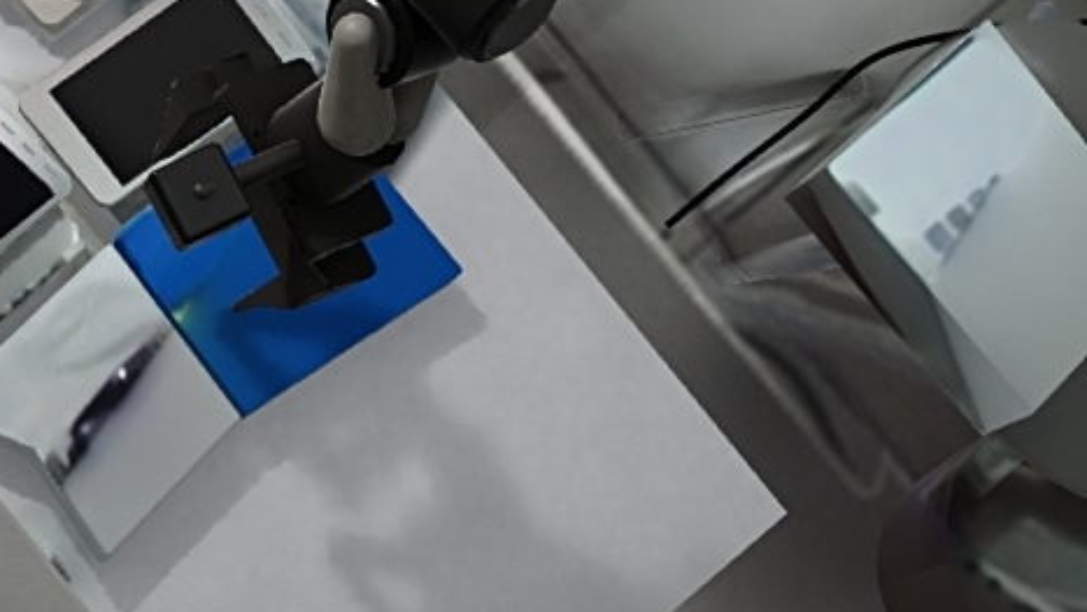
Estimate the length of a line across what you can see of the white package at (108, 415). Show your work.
True span ~ 12.5 cm
Opposite edges: (21, 328), (179, 486)
Span in pixels = sqrt((179 - 21)**2 + (486 - 328)**2) = 223 px
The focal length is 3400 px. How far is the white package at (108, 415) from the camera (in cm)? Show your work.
Distance = focal length * true span / span in pixels = 3400 * 12.5 / 223 = 190.6 cm
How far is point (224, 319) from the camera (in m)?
1.927
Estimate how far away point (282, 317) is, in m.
1.934
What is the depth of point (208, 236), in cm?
170.4
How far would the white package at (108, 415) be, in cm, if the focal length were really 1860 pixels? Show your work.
Distance = focal length * true span / span in pixels = 1860 * 12.5 / 223 = 104.3 cm
